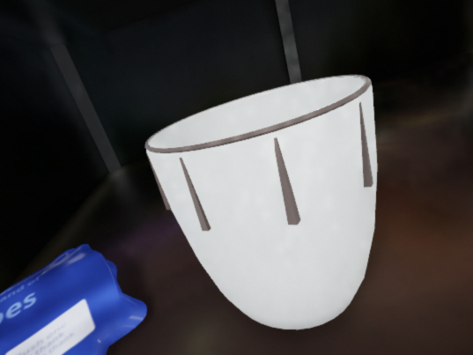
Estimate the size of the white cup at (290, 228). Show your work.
Real size ≈ 10.2 cm
Edges: (252, 94), (318, 325)
Apparent size = sqrt((318 - 252)^2 + (325 - 94)^2) = 240 px
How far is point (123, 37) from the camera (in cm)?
37.9
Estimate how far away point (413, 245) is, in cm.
10.7
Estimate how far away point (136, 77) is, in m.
0.399
